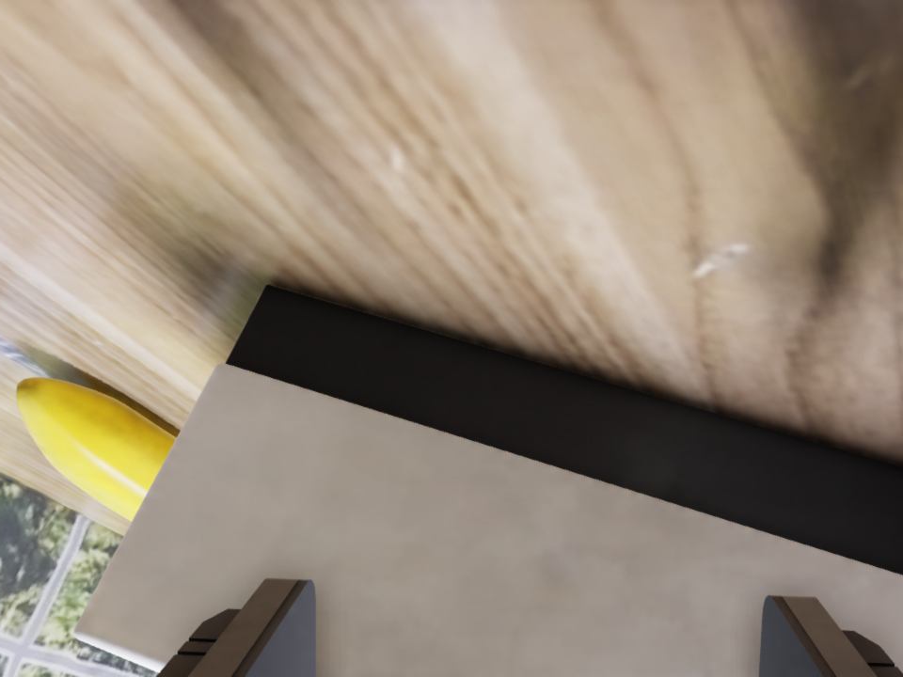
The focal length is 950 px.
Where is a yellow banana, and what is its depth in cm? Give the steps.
Pixel: (114, 469)
Edges: (61, 473), (111, 396)
Apparent size = √((111 - 61)² + (473 - 396)²) = 92 px
Real size ≈ 3.1 cm
Distance = focal length · real size / apparent size = 950 · 3.1 / 92 = 32.0 cm
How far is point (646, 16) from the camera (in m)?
0.110
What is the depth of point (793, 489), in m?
0.185
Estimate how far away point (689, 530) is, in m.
0.180
